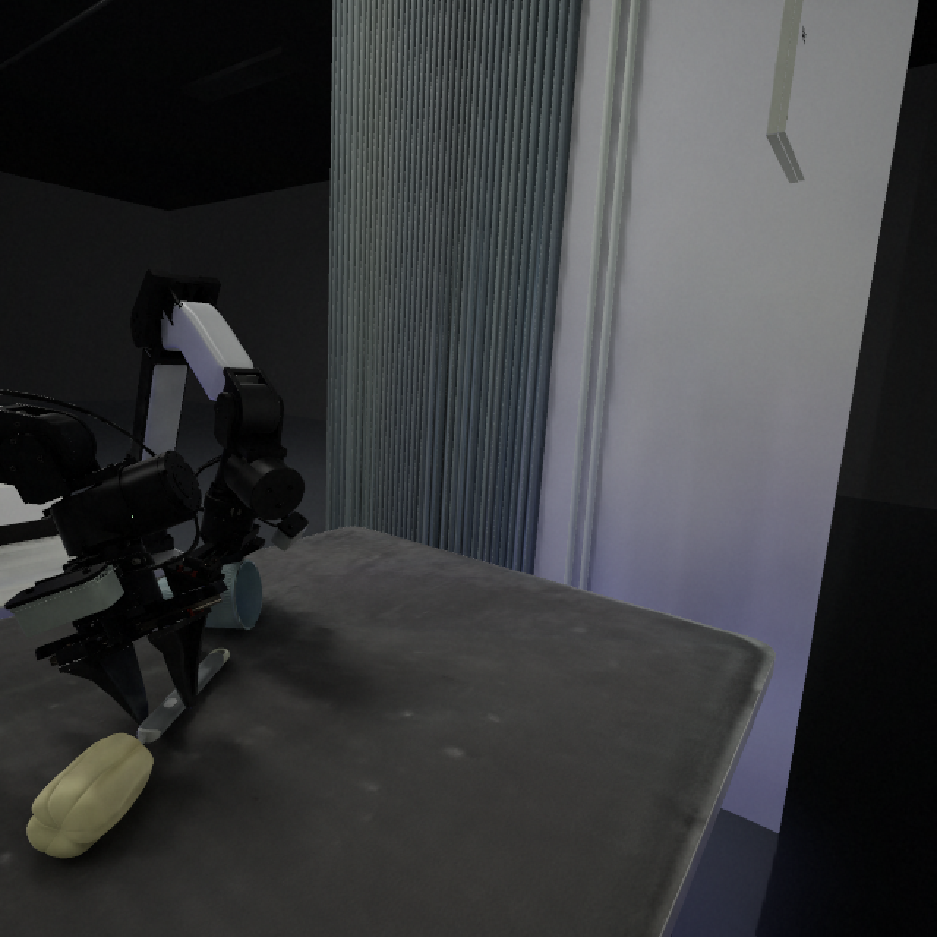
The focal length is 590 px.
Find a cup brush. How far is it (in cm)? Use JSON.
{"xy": [91, 794], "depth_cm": 38.6}
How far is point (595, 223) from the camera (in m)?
1.479
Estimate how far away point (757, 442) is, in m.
1.342
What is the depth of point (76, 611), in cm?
43.4
